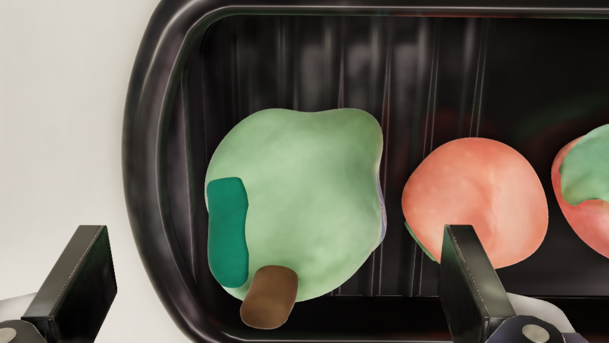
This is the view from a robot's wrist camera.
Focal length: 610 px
### Please report the distance between the lens and the red toy fruit at 492,178. (Unit: mm)
I'd estimate 210 mm.

### Estimate the camera's range to the green toy pear at 316,236. (Unit: mm)
Maybe 167 mm.

### Is the surface at 504,222 nearer than 400 mm to the camera or not?
Yes

### Where along the depth axis is the surface at 405,300, counting from the camera (mm)?
Roughly 264 mm from the viewpoint.

### From where the camera is, is the surface at 78,279 the more distant one compared to the surface at 148,259?
No

### Report the point-to-point distance between the red toy fruit at 492,178 and the surface at 405,300. (Unit: mm)
It comes to 79 mm.

### Does the surface at 2,97 sit beyond the 400 mm mark from the camera?
No

